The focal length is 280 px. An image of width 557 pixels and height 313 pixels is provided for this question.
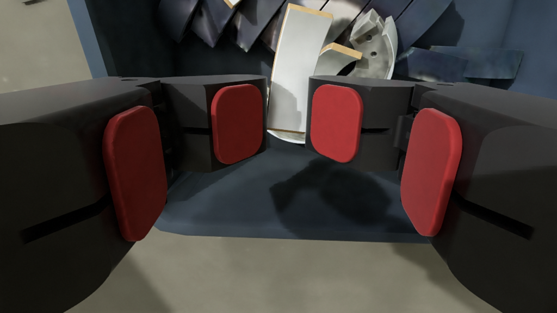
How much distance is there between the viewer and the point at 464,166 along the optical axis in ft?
0.209

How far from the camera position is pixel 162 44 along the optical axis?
0.209 m

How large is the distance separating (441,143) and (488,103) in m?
0.016

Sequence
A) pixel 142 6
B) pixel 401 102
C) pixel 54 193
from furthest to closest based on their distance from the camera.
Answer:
1. pixel 142 6
2. pixel 401 102
3. pixel 54 193

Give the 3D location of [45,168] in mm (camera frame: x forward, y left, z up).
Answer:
(50, 42, -2)

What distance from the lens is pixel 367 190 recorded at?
220 mm

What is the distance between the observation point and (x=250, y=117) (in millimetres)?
128

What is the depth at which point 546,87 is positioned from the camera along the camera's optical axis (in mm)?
195

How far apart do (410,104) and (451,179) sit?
58mm

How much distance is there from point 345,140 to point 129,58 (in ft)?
0.445

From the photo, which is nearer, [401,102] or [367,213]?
[401,102]

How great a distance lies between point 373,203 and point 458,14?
0.545ft

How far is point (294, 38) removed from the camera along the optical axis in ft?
0.460

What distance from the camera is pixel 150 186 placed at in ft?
0.260

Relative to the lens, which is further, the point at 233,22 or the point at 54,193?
the point at 233,22

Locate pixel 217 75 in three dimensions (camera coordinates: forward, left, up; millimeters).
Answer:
(140, 31, 41)

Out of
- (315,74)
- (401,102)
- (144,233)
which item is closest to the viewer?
(144,233)

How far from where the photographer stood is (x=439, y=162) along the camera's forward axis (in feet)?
0.229

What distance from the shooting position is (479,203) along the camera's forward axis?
60mm

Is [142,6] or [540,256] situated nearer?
[540,256]

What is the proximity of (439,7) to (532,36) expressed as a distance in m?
0.080

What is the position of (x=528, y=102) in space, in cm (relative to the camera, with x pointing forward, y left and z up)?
(7.3, -6.6, 1.4)

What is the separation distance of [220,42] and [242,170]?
4.24 inches
